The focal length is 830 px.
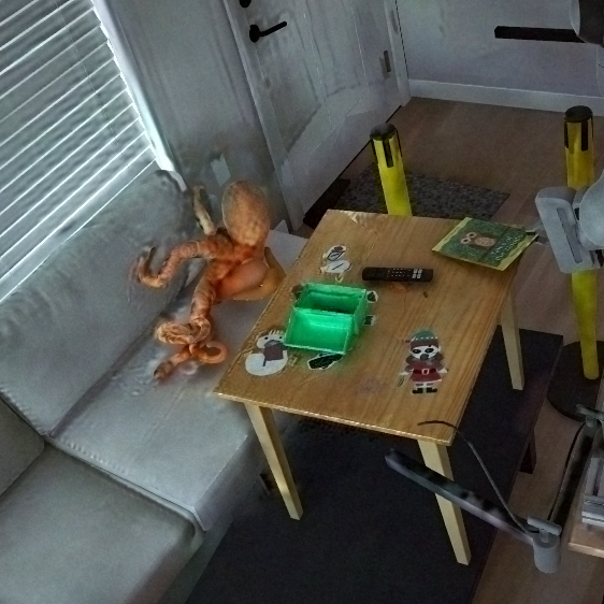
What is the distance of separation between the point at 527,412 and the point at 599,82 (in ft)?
2.940

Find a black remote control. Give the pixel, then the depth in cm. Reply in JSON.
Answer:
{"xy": [379, 274], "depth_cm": 180.5}

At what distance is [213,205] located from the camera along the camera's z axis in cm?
303.1

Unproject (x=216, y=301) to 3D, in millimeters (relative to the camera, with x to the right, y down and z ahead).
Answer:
(-278, -2, 2692)

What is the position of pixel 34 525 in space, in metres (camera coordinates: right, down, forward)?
(-0.717, 0.599, 2.218)

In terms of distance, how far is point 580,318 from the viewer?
2455 millimetres

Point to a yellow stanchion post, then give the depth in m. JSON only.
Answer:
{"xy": [396, 185], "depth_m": 2.223}

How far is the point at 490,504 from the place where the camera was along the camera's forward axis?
3.482 ft

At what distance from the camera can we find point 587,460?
111.9cm

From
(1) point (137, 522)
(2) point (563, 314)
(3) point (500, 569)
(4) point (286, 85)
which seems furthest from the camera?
(4) point (286, 85)

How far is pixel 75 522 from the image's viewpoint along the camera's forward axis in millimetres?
2193

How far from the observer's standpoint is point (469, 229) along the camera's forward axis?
1.853 metres

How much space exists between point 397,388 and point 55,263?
4.131ft

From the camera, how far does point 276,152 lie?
336.9 centimetres

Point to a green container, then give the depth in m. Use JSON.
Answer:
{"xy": [313, 334], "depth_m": 1.715}

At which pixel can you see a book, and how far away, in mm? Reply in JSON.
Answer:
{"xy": [463, 246], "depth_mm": 1810}

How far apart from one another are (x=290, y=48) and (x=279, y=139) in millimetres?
357

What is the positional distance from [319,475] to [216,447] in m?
0.336

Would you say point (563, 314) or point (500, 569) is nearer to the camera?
point (500, 569)

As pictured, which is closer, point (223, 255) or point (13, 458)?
point (13, 458)

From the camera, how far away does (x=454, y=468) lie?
2.001 meters
